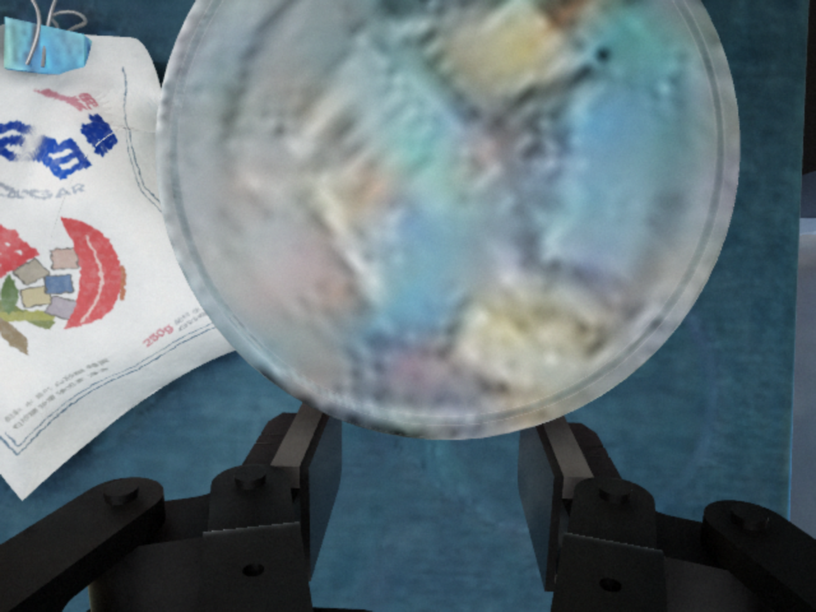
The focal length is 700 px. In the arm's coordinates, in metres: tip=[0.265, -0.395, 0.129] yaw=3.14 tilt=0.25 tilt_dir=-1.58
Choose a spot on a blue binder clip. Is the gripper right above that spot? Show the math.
Blue binder clip: at (40, 50)
Where the gripper would land: (429, 372)
Offset right in the picture ≈ -0.152 m
Offset up in the picture ≈ 0.122 m
Picture right, in the arm's axes = (cos(yaw), sin(yaw)) = (cos(3.14), sin(3.14)) = (-1.000, 0.002)
Picture up, in the arm's axes = (-sin(yaw), cos(yaw)) = (-0.002, -1.000)
Move = offset right * picture right + offset up * picture up = -0.152 * (-1.000, 0.002) + 0.122 * (-0.002, -1.000) = (0.152, -0.122) m
Target = tip + move = (0.265, -0.395) + (0.152, -0.122) = (0.417, -0.517) m
Distance to move = sqrt(0.152^2 + (-0.122)^2) = 0.195 m
Lined up (within 0.02 m)? 0.195 >= 0.02, so no
